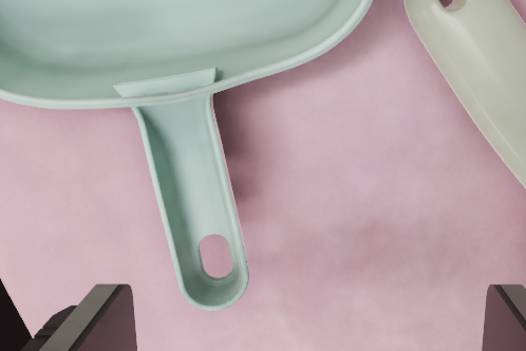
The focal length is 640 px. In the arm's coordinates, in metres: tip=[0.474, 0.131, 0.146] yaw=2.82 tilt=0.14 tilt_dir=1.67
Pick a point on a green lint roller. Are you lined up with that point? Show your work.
Green lint roller: at (510, 76)
Going straight down, the gripper lands at: (297, 178)
Offset right in the image ~ 0.065 m
Offset up in the image ~ 0.044 m
Image right, in the arm's axes = (cos(yaw), sin(yaw)) = (cos(2.82), sin(2.82)) = (-0.949, 0.316)
Image up, in the arm's axes = (-sin(yaw), cos(yaw)) = (-0.316, -0.949)
Move = offset right * image right + offset up * image up = 0.065 * (-0.949, 0.316) + 0.044 * (-0.316, -0.949) = (-0.076, -0.021) m
Target = tip + move = (0.474, 0.131) + (-0.076, -0.021) = (0.398, 0.110) m
Distance to move = sqrt((-0.076)**2 + (-0.021)**2) = 0.079 m
Lined up (within 0.02 m)? 0.079 >= 0.02, so no
